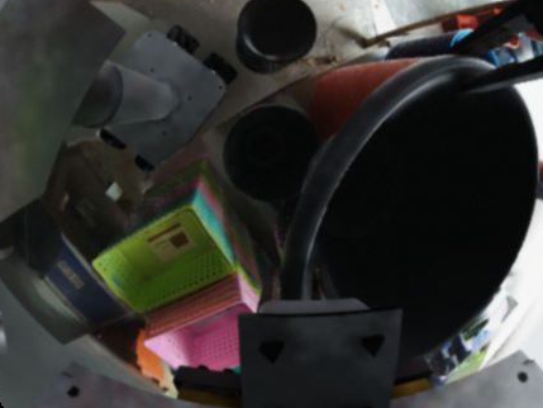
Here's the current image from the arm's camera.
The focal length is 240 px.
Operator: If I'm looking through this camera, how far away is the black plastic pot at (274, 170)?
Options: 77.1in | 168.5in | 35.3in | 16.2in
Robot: 35.3in
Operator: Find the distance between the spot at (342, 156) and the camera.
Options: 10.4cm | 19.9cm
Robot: 10.4cm
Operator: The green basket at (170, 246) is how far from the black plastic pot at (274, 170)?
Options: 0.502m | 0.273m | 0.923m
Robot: 0.502m
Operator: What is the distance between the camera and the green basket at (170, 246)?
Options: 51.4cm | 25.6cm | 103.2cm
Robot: 51.4cm
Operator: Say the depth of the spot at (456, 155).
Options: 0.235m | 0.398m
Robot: 0.235m
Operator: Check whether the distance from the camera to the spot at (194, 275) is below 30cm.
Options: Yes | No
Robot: No
